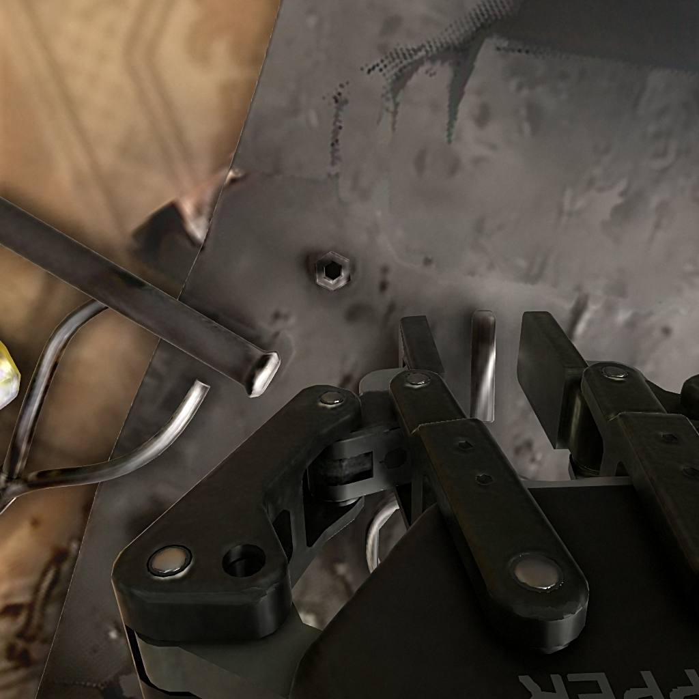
Judge whether the small hex nut located at (330,256) lies more than 4.5 inches away from the camera. -> Yes
I need to know if the small pliers located at (64,476) is closer than 10 inches to the camera. -> Yes
From the camera, how far is the spot at pixel (519,664)? Give it in inches. Leave out the unit. -> 2.6
Determine the additional camera distance of the grey metal rod located at (480,373) over the spot at pixel (572,619). Give it in inches. Leave out the unit. -> 4.3
Less than 4 inches between the lens and the spot at pixel (220,176)? -> No
How far into the scene is the spot at pixel (291,202), counting from the camera? Give it in inches. Leave out the unit. -> 7.0
Estimate how far from the lens the spot at pixel (61,299) is. Give it in inches. Leave out the unit. -> 7.3
